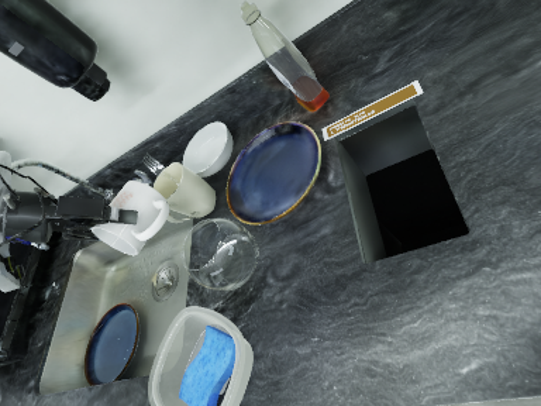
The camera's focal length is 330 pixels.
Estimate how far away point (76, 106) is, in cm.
74.2
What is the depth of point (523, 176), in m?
0.41
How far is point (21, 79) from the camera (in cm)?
67.8
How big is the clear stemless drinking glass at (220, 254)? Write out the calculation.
True size ≈ 13.3 cm
Edge pixels: (193, 227), (246, 280)
Apparent size = √((246 − 193)² + (280 − 227)²) = 75 px
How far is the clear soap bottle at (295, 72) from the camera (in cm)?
60.5
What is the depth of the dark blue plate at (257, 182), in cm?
62.6
